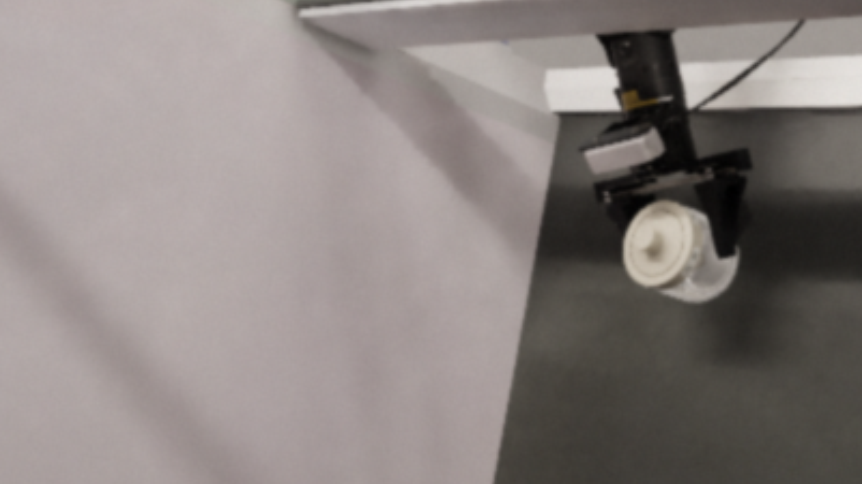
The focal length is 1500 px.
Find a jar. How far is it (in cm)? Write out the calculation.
Position in the image: (701, 274)
Opposite edges: (628, 232), (734, 272)
Size in the image = √((734 − 628)² + (272 − 232)²) = 113 px
True size ≈ 10.3 cm
Distance = focal length × true size ÷ size in the image = 1500 × 10.3 ÷ 113 = 136.7 cm
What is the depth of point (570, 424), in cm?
152.5
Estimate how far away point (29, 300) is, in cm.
118.5
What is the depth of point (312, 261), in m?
1.389
